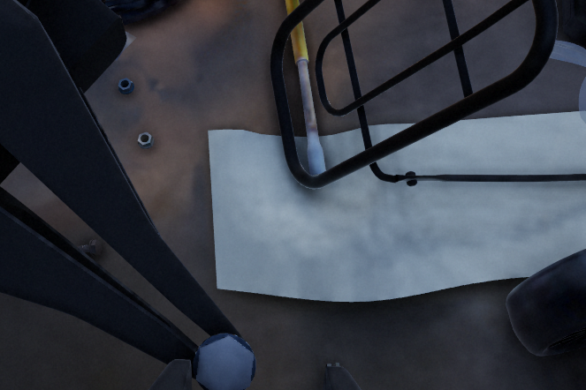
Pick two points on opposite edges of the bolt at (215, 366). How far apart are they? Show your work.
True size ≈ 1.2 cm
Opposite edges: (193, 366), (256, 366)
Size in pixels = 256 - 193 = 63 px
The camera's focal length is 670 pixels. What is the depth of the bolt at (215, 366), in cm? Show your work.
Distance = focal length × true size / size in pixels = 670 × 1.2 / 63 = 12.8 cm
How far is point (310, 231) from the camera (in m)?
0.47
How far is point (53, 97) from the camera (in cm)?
11.7
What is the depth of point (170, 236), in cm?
49.5
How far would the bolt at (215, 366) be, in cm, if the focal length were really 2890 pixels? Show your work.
Distance = focal length × true size / size in pixels = 2890 × 1.2 / 63 = 55.0 cm
